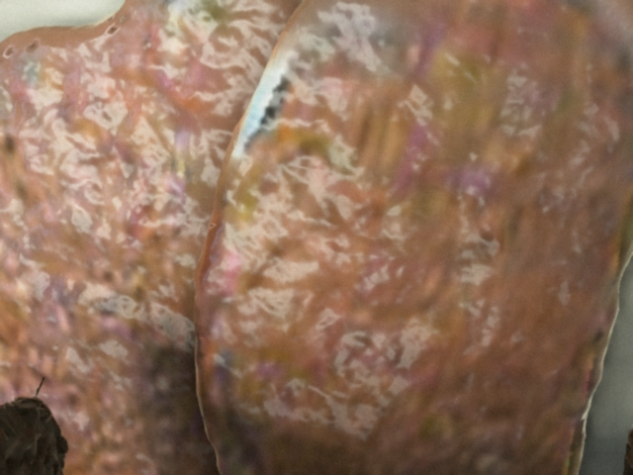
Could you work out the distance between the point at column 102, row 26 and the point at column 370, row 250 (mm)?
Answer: Approximately 53 millimetres.
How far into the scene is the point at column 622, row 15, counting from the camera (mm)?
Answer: Somewhere near 94 millimetres.
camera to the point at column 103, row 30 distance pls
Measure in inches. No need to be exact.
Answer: That's 4 inches.
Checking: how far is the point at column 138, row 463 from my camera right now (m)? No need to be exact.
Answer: Its depth is about 0.13 metres.
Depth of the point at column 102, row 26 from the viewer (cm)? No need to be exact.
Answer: 11 centimetres or so.
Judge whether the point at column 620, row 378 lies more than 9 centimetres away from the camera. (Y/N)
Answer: Y
